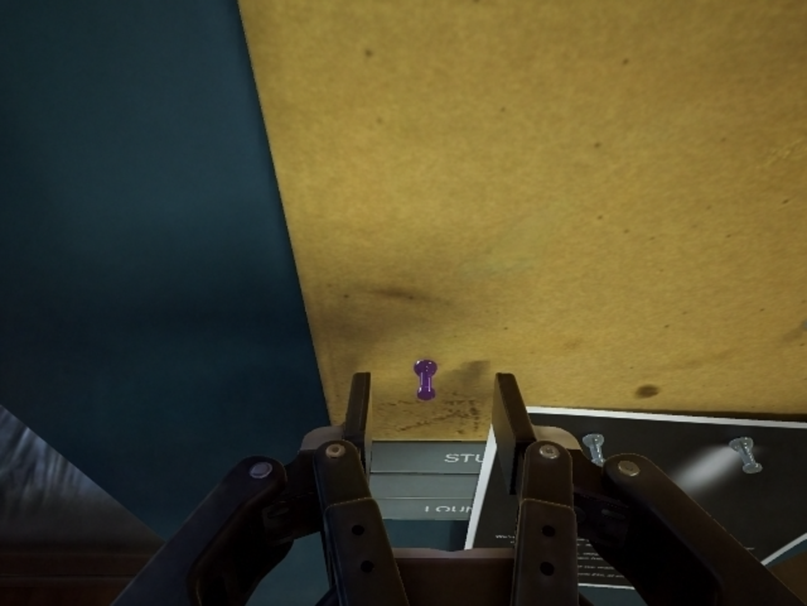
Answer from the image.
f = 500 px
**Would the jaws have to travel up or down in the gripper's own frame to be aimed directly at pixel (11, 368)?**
down

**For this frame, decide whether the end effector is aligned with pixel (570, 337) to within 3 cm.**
no

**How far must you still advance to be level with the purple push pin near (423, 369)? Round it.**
roughly 1 cm

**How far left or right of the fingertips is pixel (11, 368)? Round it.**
left 18 cm

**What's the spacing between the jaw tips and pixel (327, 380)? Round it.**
roughly 5 cm

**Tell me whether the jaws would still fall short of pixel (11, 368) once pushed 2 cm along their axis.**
yes

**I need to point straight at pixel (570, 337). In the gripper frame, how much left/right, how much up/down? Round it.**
right 5 cm, up 2 cm

